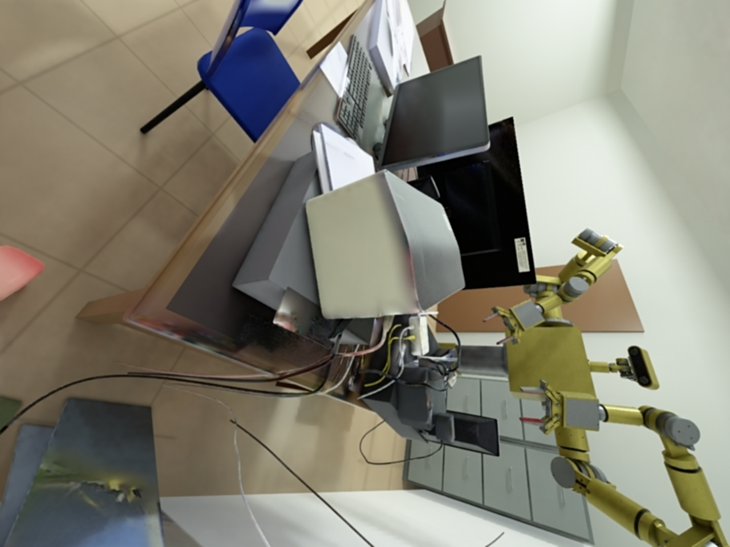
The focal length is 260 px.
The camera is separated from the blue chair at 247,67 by 35.2 in.
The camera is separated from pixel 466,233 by 39.3 in.
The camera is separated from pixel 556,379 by 41.8 in.
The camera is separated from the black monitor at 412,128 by 35.0 in.
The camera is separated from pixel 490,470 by 79.7 in.
